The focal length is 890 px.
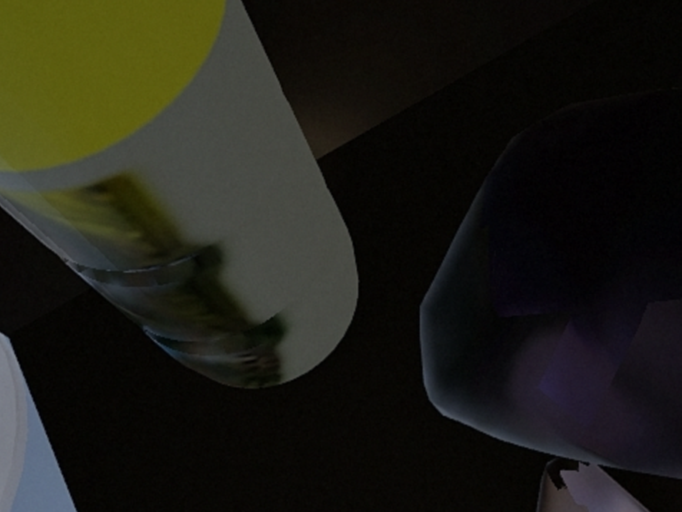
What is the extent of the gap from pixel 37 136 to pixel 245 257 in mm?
75

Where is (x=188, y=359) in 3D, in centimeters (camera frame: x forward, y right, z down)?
(28.7, -4.8, 3.3)

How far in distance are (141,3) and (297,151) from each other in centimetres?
8.4

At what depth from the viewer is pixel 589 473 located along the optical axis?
0.261 m

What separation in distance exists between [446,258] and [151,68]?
0.105 m

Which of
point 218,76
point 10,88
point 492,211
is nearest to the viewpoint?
point 10,88

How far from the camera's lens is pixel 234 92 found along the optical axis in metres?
0.198

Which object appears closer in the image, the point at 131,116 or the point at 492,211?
the point at 131,116

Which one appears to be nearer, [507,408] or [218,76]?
[218,76]

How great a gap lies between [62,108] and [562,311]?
0.376 ft

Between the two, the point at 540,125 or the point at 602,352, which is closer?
the point at 602,352

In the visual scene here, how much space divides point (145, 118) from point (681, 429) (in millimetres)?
140

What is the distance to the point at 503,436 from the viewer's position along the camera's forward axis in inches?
9.59

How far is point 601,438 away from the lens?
20.9 cm

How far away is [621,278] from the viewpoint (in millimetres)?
194

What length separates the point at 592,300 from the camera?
19.7cm

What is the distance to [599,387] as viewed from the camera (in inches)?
7.94

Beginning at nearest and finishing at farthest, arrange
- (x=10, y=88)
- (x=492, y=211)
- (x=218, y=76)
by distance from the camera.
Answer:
(x=10, y=88)
(x=218, y=76)
(x=492, y=211)

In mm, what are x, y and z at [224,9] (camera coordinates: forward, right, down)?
(189, -25, -52)

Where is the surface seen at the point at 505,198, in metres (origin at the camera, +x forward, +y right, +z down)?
(0.219, 0.041, -0.014)

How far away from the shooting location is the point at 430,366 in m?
0.249

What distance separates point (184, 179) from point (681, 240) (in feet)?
0.363

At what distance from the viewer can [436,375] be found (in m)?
0.244
